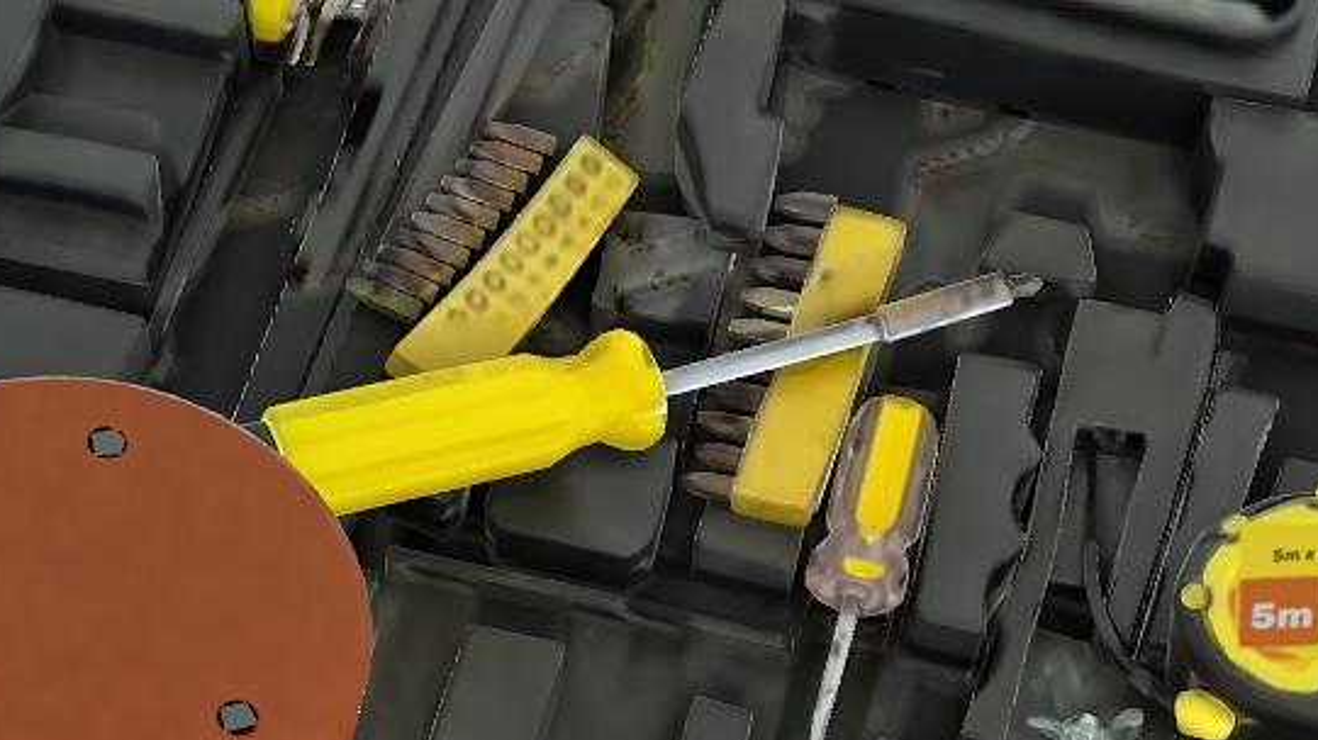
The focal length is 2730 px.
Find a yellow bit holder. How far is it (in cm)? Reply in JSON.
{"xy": [598, 198], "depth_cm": 66.6}
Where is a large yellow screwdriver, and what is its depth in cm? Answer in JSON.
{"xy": [561, 397], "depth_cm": 61.1}
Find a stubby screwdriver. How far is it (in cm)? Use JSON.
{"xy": [883, 514], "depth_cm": 61.7}
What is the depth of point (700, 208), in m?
0.68
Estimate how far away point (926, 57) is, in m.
0.70
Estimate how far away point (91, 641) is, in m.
0.31
